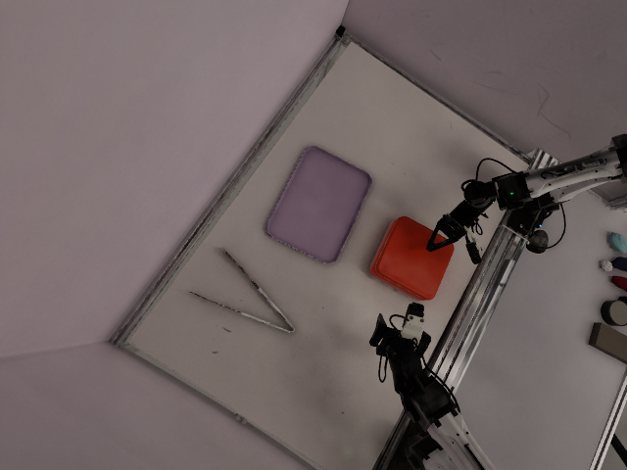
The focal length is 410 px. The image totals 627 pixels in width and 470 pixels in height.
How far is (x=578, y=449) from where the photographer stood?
1.173 m

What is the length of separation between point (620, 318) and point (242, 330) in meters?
1.135

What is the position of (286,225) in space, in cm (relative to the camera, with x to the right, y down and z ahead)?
(-7.5, -2.6, 115.0)

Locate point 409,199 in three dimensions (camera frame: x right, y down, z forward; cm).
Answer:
(29.1, -10.8, 123.6)

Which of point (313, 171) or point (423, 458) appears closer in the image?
point (423, 458)

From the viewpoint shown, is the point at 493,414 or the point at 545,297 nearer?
the point at 493,414

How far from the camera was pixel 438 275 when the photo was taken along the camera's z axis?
44.58 inches

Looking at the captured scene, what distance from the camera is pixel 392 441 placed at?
43.09 inches

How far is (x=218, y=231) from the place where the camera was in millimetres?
1116

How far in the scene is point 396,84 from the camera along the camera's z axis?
130.8cm

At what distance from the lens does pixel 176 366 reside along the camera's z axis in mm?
1030

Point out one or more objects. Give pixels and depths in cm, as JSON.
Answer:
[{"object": "orange square lid", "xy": [402, 246], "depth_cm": 113.0}, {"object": "purple tray", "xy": [324, 180], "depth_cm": 119.7}, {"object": "orange box", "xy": [372, 271], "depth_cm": 114.1}, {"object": "dark cylinder", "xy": [614, 314], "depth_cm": 124.8}, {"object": "grey-brown rectangular box", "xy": [617, 343], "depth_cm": 123.2}]

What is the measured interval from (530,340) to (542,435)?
10.29 inches

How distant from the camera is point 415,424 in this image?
3.562ft

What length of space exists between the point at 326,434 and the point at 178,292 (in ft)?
1.742

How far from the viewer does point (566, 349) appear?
4.035 feet

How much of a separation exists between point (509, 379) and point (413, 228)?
0.519 m

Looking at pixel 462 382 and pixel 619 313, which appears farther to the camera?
pixel 619 313
